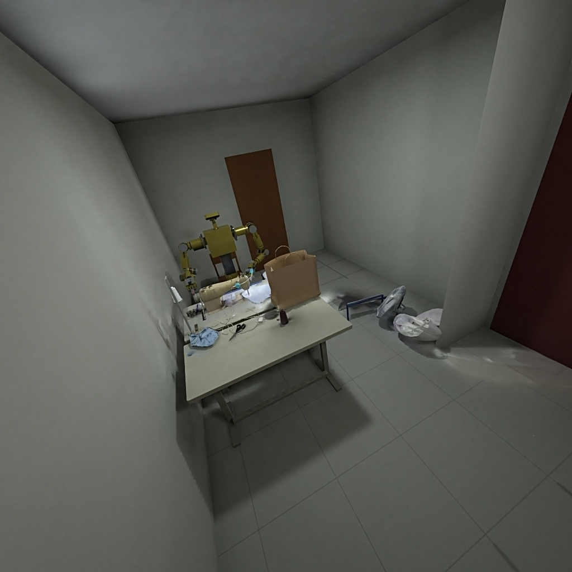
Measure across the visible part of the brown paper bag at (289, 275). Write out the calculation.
Actual size ≈ 43.1 cm
Edge pixels: (268, 280), (317, 270)
Size in the image = √((317 - 268)² + (280 - 270)²) = 50 px
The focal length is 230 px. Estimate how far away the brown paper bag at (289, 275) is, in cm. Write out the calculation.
Distance = focal length · actual size / size in the image = 230 · 43.1 / 50 = 198.3 cm
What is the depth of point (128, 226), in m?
2.007
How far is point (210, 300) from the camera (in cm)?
211.6
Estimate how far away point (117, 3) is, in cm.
107.4
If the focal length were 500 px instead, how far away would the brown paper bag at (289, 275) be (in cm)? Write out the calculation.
Distance = focal length · actual size / size in the image = 500 · 43.1 / 50 = 431.0 cm
